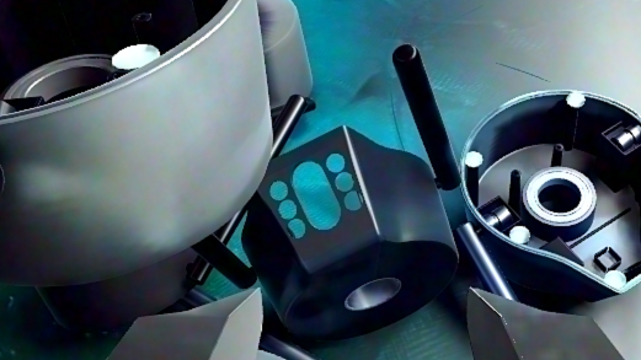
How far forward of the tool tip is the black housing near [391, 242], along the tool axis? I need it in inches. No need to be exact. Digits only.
11
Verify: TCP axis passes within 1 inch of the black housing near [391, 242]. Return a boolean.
false
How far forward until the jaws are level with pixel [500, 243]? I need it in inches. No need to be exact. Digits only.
13
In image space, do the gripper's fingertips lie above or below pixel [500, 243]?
below
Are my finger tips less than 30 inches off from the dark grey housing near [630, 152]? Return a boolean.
true
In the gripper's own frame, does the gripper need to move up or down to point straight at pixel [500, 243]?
down
